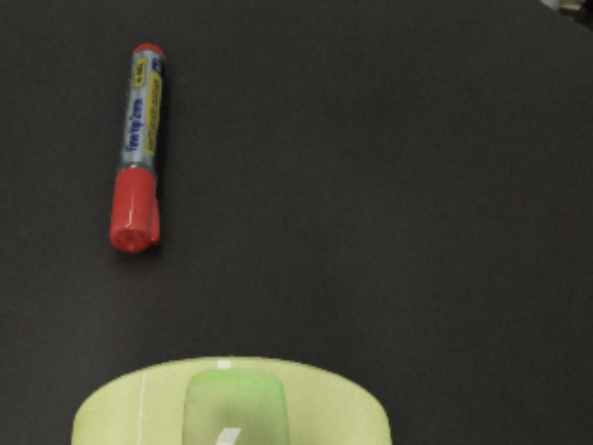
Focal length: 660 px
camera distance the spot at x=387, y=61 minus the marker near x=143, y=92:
64 millimetres
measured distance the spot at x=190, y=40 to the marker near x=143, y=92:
77 millimetres
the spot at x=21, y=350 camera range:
237 millimetres
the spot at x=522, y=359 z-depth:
256 millimetres
